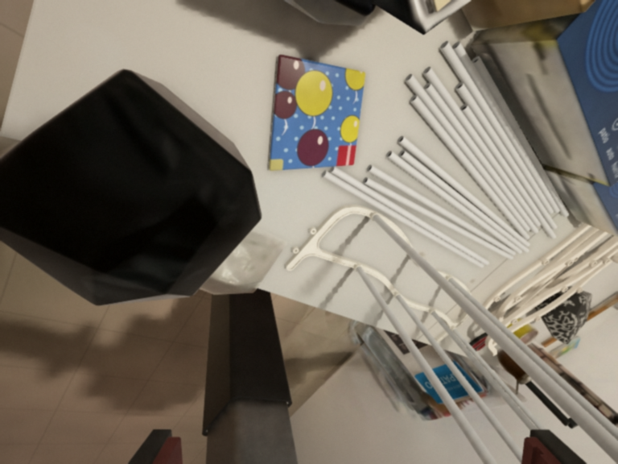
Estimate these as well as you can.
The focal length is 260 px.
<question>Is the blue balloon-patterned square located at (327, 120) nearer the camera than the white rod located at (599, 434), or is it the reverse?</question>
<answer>The white rod</answer>
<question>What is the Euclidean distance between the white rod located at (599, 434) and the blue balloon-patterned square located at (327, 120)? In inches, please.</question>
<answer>Approximately 14.9 in</answer>
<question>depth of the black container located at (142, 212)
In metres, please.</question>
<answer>Approximately 0.184 m</answer>
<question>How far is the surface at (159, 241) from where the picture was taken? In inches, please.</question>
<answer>Approximately 7.8 in</answer>
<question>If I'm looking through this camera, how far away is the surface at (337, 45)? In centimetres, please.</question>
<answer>Approximately 31.5 cm</answer>
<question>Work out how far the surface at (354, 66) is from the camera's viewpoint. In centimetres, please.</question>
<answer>Approximately 33.2 cm</answer>
